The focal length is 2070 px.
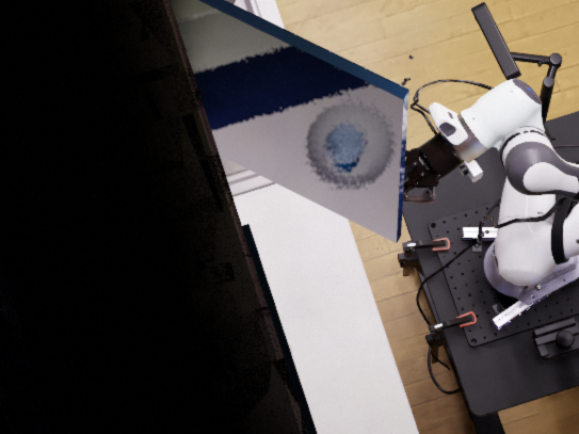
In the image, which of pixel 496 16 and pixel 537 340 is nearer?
pixel 537 340

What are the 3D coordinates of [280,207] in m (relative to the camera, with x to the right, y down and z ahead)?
(-0.019, -0.022, 4.643)

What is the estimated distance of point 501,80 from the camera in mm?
5623

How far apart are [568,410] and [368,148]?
79.00 inches

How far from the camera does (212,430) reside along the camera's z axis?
2.69 m

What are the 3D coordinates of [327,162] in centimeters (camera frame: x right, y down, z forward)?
(6.9, -9.8, 374.9)

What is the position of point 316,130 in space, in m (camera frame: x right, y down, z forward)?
(0.046, -0.150, 3.605)

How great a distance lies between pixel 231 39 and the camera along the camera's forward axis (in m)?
3.38

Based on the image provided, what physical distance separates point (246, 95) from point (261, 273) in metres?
0.56

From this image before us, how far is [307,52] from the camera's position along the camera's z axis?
3.25 meters

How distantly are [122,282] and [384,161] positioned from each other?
619 mm

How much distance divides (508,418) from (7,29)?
2459 millimetres

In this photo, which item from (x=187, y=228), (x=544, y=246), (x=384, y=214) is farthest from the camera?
(x=544, y=246)

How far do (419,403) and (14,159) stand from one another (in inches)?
93.25

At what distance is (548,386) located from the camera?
455.8 centimetres

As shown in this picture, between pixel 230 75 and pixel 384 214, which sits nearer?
pixel 230 75

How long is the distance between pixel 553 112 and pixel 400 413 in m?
1.38

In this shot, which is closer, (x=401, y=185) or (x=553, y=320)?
(x=401, y=185)

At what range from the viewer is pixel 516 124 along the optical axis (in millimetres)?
3858

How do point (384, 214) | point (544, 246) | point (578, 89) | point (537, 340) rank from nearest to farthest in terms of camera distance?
point (384, 214)
point (544, 246)
point (537, 340)
point (578, 89)

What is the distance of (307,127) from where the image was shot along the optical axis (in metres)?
3.61

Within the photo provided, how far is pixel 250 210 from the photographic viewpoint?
4.64 m

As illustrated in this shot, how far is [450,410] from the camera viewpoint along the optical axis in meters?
5.38
